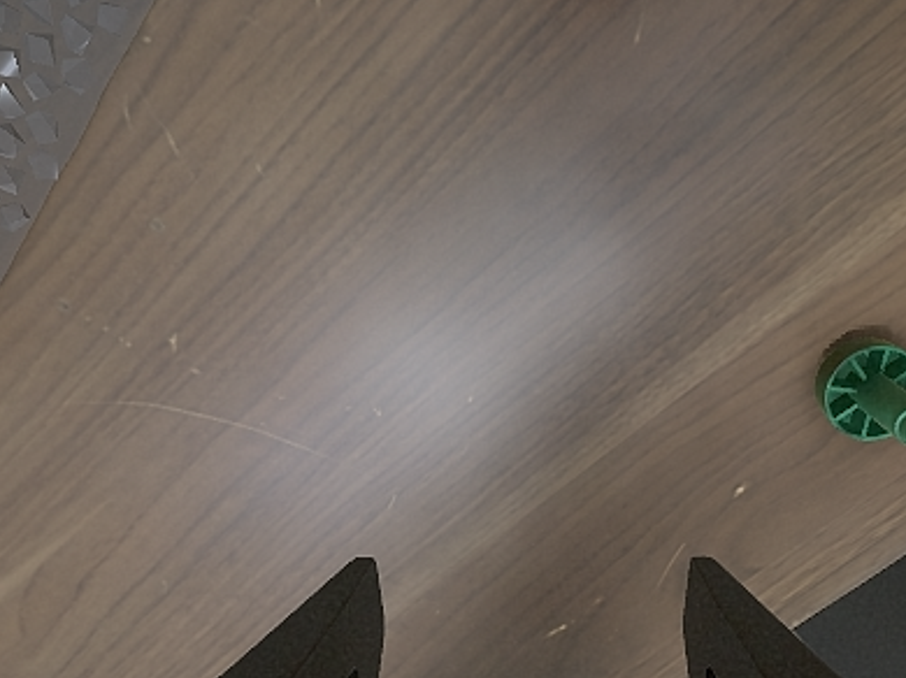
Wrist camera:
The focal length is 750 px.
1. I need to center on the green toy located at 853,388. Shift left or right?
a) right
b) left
a)
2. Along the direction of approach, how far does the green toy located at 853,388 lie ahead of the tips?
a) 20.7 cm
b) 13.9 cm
b)
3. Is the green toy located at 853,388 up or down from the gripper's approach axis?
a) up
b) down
b)
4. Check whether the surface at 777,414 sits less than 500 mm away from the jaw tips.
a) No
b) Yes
b)
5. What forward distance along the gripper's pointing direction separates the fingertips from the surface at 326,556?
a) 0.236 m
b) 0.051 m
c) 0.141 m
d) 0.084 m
c)
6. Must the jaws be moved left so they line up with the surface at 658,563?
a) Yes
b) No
b)
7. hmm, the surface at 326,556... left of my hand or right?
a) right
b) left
b)
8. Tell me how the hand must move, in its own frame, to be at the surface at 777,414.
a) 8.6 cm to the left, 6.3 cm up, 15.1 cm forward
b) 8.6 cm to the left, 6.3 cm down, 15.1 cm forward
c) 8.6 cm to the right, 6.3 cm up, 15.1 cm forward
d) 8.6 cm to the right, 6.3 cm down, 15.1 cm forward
d)
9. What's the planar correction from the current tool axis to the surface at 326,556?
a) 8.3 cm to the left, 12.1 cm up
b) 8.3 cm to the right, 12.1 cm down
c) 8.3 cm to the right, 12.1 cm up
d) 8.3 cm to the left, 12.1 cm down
d)
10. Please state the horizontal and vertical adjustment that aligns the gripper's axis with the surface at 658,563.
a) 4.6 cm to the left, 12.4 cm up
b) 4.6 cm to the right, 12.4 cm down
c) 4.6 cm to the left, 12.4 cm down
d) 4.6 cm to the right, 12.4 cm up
b)
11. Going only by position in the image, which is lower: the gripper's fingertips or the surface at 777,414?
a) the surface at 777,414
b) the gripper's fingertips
b)
